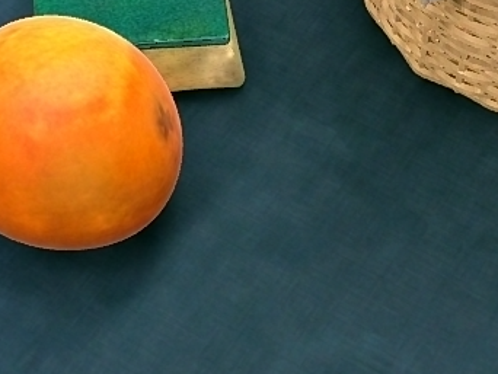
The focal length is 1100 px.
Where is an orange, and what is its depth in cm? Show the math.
Position in the image: (58, 121)
Edges: (58, 16), (58, 249)
Apparent size = 249 - 16 = 233 px
Physical size ≈ 7.2 cm
Distance = focal length × physical size / apparent size = 1100 × 7.2 / 233 = 34.0 cm
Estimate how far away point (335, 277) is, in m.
0.38
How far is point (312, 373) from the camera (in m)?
0.36
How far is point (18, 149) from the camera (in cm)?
31.7
